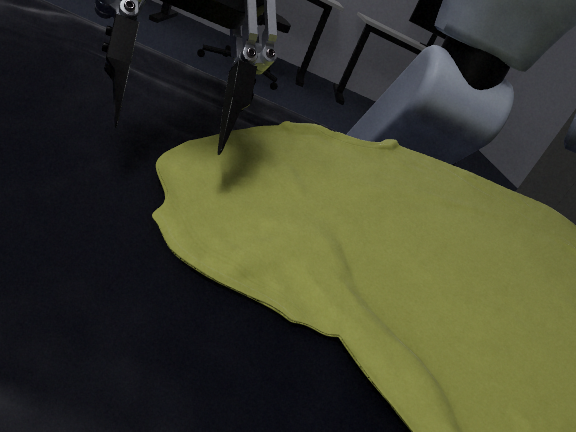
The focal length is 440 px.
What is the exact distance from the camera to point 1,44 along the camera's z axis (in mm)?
362

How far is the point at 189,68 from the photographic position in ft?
1.667

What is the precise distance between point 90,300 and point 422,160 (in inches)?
18.78

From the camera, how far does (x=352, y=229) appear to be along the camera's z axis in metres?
0.325

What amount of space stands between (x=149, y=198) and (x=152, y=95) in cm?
17.4

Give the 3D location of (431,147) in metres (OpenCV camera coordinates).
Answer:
(0.276, -0.131, 0.818)

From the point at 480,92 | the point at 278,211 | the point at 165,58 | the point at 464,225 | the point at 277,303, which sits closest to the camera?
the point at 277,303

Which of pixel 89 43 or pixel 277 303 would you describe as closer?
pixel 277 303

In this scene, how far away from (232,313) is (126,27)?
167 mm

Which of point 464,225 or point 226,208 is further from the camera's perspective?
point 464,225

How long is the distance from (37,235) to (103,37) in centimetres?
34.0

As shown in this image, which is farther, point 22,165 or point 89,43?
point 89,43

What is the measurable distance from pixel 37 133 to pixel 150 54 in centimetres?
25.0

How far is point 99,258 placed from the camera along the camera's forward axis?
0.685ft

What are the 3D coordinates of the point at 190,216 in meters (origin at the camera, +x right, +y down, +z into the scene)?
(-0.056, 0.000, 0.258)

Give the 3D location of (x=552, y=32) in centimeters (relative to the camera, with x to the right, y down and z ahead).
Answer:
(41.4, -28.8, 65.2)

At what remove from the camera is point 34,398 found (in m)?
0.147

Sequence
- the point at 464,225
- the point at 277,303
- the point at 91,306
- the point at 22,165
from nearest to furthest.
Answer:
the point at 91,306 < the point at 277,303 < the point at 22,165 < the point at 464,225

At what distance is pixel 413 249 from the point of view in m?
0.336

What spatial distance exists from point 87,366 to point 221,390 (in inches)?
1.93

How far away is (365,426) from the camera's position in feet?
0.600

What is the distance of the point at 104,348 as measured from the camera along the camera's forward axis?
0.171 m

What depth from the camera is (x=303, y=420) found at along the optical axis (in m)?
0.175
